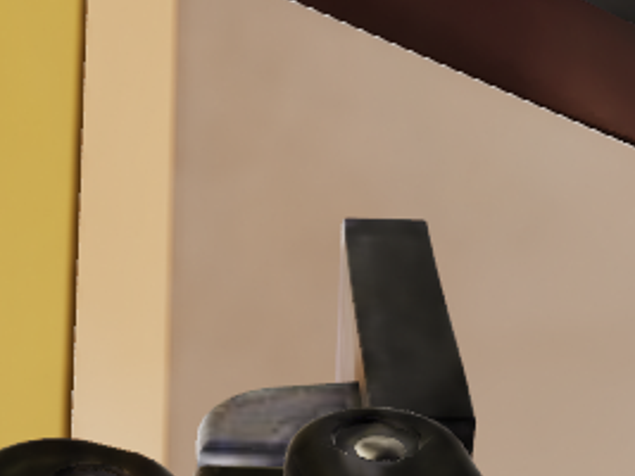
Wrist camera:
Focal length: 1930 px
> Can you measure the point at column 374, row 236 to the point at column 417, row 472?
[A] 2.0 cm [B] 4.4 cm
B
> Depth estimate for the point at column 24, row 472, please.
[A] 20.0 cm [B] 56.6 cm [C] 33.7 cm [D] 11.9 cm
D
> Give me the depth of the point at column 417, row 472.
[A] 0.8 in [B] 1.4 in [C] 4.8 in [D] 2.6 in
C
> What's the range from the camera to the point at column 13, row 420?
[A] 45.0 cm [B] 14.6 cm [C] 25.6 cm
C
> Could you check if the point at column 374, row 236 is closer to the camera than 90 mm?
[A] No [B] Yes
A
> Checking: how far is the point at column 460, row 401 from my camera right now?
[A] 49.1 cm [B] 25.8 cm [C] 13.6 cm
C
